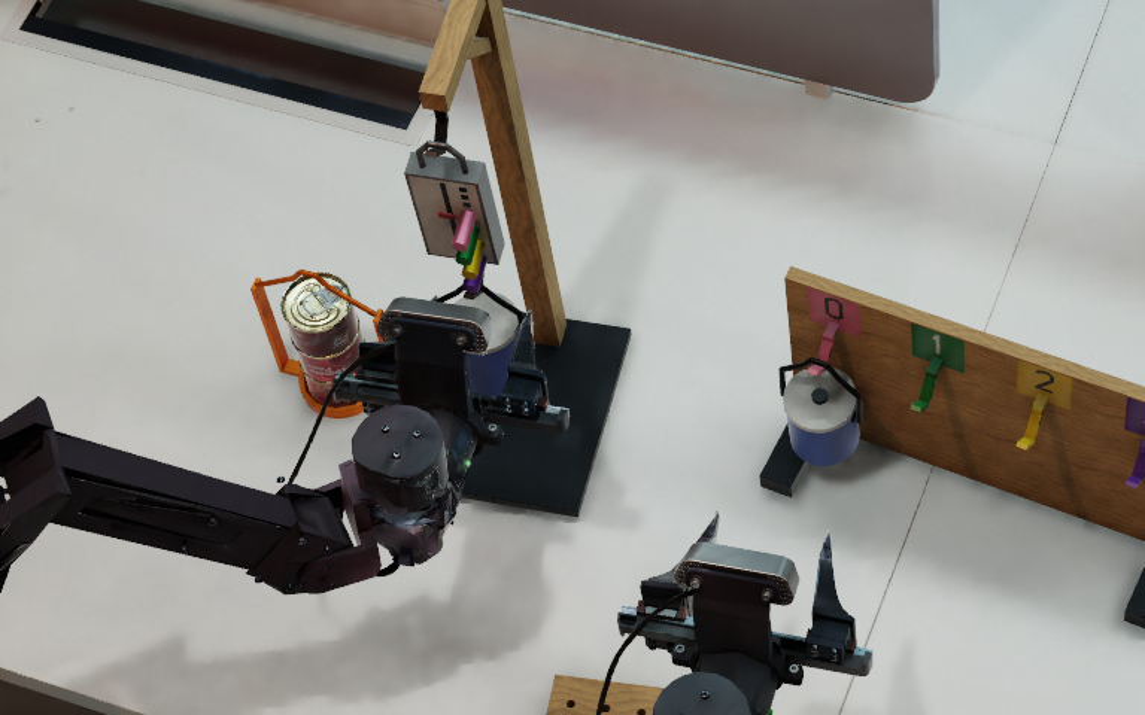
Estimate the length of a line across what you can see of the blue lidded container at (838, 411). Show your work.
True span ≈ 5.6 cm
Edge pixels: (787, 418), (861, 402)
Apparent span = sqrt((861 - 787)^2 + (418 - 402)^2) = 76 px
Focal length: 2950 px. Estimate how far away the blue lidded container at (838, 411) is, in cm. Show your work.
Distance from the camera = focal length * true span / apparent span = 2950 * 5.6 / 76 = 217.4 cm
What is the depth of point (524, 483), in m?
2.25
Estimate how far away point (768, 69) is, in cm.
242.7
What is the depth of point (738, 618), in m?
1.90
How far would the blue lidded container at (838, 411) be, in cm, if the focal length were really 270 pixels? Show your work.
Distance from the camera = focal length * true span / apparent span = 270 * 5.6 / 76 = 19.9 cm
